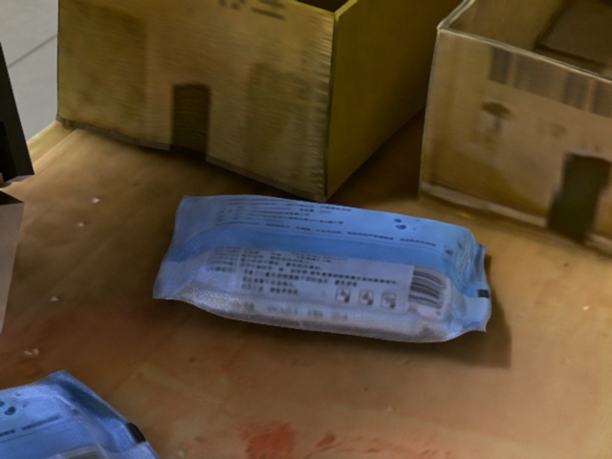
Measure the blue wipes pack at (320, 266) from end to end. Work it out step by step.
Real span ≈ 12.3 cm
Edge pixels: (169, 247), (490, 289)
Apparent span = √((490 − 169)² + (289 − 247)²) = 324 px
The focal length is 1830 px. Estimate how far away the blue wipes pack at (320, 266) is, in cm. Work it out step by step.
Depth = focal length × real span ÷ apparent span = 1830 × 12.3 ÷ 324 = 69.5 cm
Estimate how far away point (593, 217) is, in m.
0.73
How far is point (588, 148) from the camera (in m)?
0.71
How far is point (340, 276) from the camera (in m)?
0.67
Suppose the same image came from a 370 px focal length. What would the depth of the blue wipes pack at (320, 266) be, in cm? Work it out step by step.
Depth = focal length × real span ÷ apparent span = 370 × 12.3 ÷ 324 = 14.0 cm
